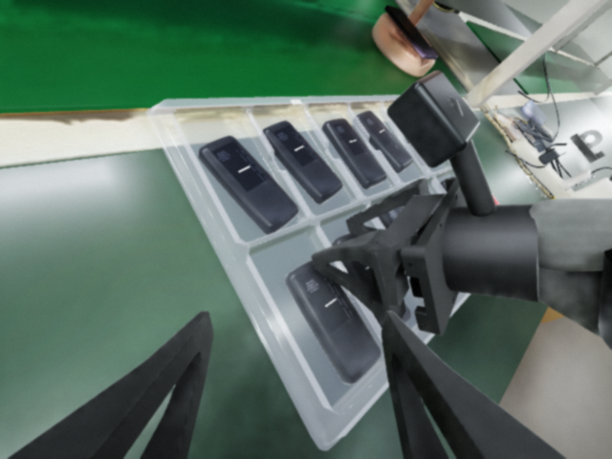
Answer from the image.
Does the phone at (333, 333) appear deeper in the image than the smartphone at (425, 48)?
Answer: no
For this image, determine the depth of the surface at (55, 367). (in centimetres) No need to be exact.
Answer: approx. 18cm
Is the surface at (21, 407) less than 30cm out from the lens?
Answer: yes
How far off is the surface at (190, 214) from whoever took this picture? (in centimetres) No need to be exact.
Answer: approx. 26cm
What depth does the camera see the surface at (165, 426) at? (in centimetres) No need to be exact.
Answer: approx. 10cm
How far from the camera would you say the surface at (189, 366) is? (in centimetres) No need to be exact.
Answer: approx. 11cm
